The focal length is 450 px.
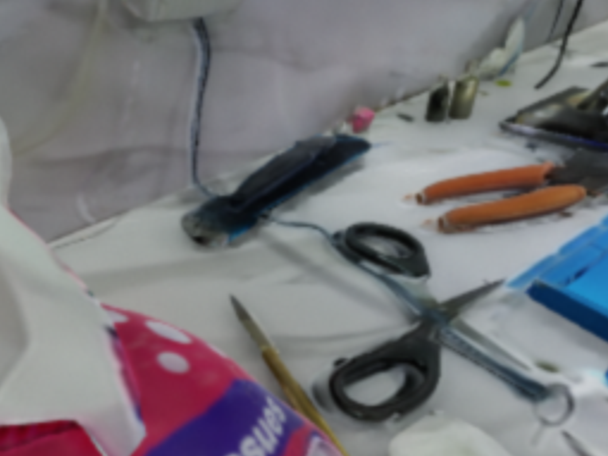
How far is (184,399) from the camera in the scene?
0.088m

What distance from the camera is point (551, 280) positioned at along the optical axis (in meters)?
0.237

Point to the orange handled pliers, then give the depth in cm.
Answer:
(606,177), 31.2 cm

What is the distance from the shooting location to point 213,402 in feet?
0.295

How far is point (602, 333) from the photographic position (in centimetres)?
21.9

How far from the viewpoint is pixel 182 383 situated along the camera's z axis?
0.091 m

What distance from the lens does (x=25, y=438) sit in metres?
0.086

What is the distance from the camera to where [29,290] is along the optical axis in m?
0.096

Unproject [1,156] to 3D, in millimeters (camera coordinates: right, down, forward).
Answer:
(-97, -22, 137)

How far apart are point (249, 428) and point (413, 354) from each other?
12.5cm

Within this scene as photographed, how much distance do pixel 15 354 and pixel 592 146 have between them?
378mm

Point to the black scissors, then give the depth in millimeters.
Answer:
[404, 349], 202 millimeters

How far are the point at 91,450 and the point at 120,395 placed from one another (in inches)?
0.50

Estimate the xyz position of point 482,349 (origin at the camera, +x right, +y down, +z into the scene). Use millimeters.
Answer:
(78, 57, 211)

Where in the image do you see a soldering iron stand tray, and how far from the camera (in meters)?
[568,111], 0.385 meters

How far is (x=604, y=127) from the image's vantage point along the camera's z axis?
1.181ft
